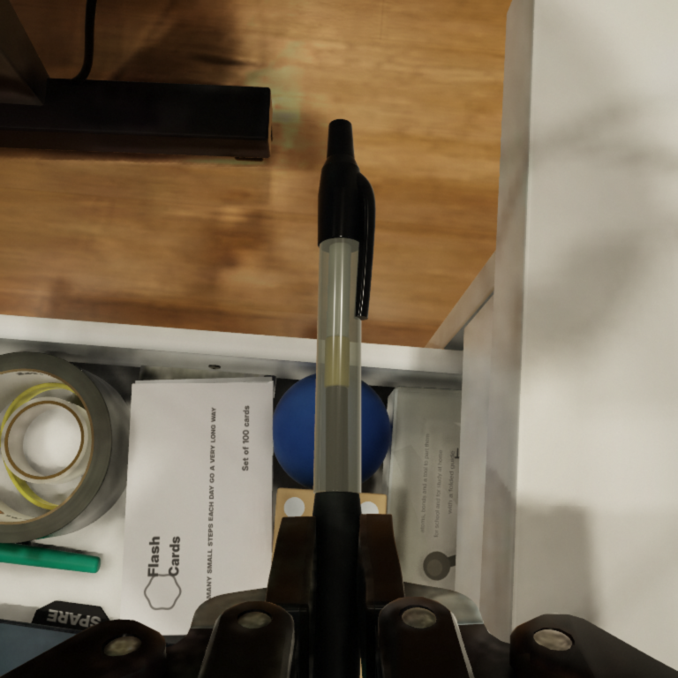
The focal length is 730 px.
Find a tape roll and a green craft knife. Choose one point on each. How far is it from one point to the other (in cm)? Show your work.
Tape roll: at (41, 404), depth ≈ 40.7 cm
Green craft knife: at (44, 556), depth ≈ 39.9 cm
Gap across the image ≈ 8.3 cm
Depth gap = 40.7 − 39.9 = 0.8 cm
Straight-line distance = √(gap across the image² + depth gap²) = √(8.3² + 0.8²) = 8.3 cm
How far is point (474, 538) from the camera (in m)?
0.288
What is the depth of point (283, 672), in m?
0.095
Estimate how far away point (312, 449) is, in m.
0.366
